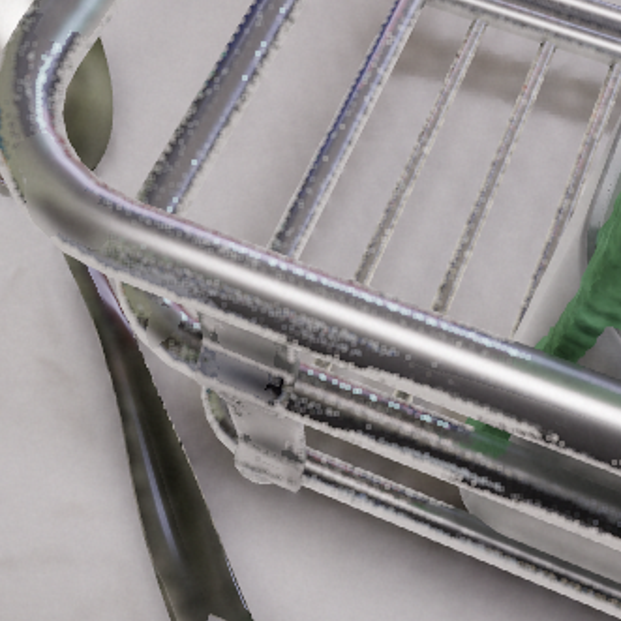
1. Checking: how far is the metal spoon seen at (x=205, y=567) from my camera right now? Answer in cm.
Approx. 20.2 cm.
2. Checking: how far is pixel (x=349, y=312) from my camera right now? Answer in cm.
Approx. 9.7 cm.
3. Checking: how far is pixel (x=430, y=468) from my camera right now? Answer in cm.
Approx. 13.6 cm.
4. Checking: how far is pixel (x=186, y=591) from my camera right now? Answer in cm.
Approx. 19.8 cm.
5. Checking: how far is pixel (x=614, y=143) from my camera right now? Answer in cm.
Approx. 10.4 cm.
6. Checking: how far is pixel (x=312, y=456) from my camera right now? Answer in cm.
Approx. 19.6 cm.
